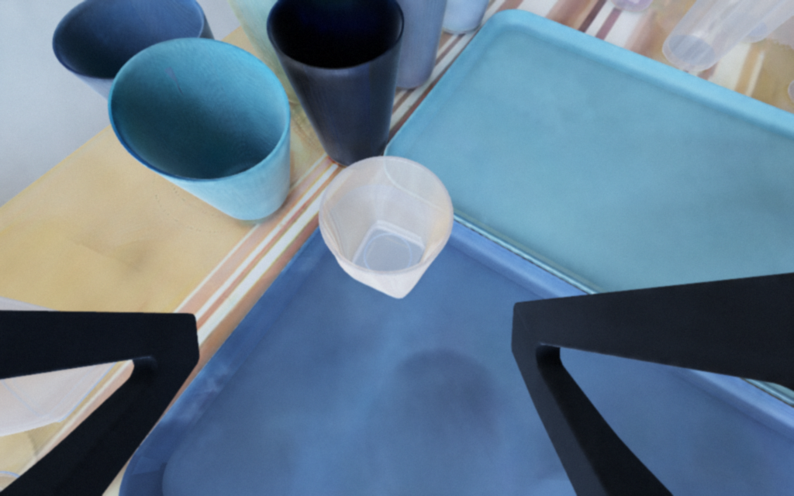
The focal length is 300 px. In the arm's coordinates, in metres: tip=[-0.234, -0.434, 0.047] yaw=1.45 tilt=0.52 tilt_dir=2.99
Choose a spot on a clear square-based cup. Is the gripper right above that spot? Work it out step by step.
Clear square-based cup: at (375, 215)
Spot straight below the gripper: (376, 352)
Error right in the picture: about -0.002 m
Error up in the picture: about 0.093 m
Picture right, in the arm's axes = (cos(yaw), sin(yaw)) = (cos(1.45), sin(1.45)) = (0.121, 0.993)
Picture up, in the arm's axes = (-sin(yaw), cos(yaw)) = (-0.993, 0.121)
Move = error right * picture right + error up * picture up = -0.002 * (0.121, 0.993) + 0.093 * (-0.993, 0.121) = (-0.093, 0.009) m
Goal = tip + move = (-0.234, -0.434) + (-0.093, 0.009) = (-0.327, -0.425) m
Distance to move = sqrt((-0.093)^2 + 0.009^2) = 0.093 m
Lined up (within 0.02 m)? 0.093 >= 0.02, so no
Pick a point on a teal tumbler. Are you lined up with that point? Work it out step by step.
Teal tumbler: at (207, 154)
Spot straight below the gripper: (376, 352)
Error right in the picture: about -0.124 m
Error up in the picture: about 0.135 m
Picture right, in the arm's axes = (cos(yaw), sin(yaw)) = (cos(1.45), sin(1.45)) = (0.121, 0.993)
Picture up, in the arm's axes = (-sin(yaw), cos(yaw)) = (-0.993, 0.121)
Move = error right * picture right + error up * picture up = -0.124 * (0.121, 0.993) + 0.135 * (-0.993, 0.121) = (-0.149, -0.107) m
Goal = tip + move = (-0.234, -0.434) + (-0.149, -0.107) = (-0.383, -0.541) m
Distance to move = sqrt((-0.149)^2 + (-0.107)^2) = 0.183 m
Lined up (within 0.02 m)? 0.183 >= 0.02, so no
